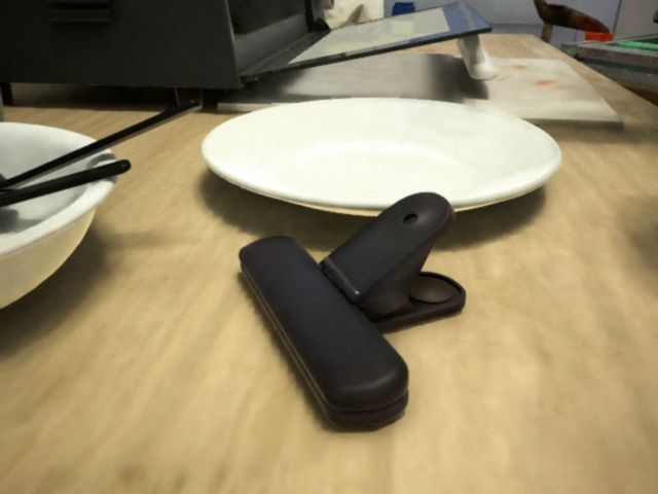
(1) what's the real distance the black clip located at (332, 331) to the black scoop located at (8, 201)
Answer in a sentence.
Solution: As the crow flies, the black clip located at (332, 331) to the black scoop located at (8, 201) is 11.6 centimetres.
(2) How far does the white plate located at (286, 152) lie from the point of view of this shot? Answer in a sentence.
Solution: In camera coordinates, the white plate located at (286, 152) has a depth of 29.2 centimetres.
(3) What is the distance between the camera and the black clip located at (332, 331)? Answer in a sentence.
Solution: The black clip located at (332, 331) has a depth from the camera of 13.7 centimetres.
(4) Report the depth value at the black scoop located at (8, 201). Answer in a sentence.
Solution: The black scoop located at (8, 201) lies at roughly 17.1 centimetres from the camera.
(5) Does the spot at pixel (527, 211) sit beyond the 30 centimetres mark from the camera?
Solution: no
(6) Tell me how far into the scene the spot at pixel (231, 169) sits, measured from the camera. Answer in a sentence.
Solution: The spot at pixel (231, 169) is at a depth of 23.6 centimetres.
